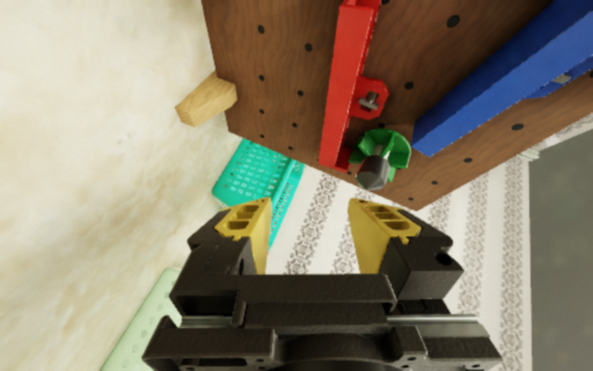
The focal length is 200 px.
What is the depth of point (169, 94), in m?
0.175
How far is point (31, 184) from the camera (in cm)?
11.2
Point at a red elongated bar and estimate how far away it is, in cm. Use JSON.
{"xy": [351, 89], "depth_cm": 13.6}
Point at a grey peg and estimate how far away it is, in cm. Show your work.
Position in the image: (376, 180)
Edges: (366, 190), (380, 156)
Size in the image = √((380 - 366)² + (190 - 156)²) = 37 px
Actual size ≈ 3.2 cm
Depth = focal length · actual size / size in the image = 200 · 3.2 / 37 = 17.3 cm
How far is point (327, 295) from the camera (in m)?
0.061
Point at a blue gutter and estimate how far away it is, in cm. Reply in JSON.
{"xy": [504, 78], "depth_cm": 10.2}
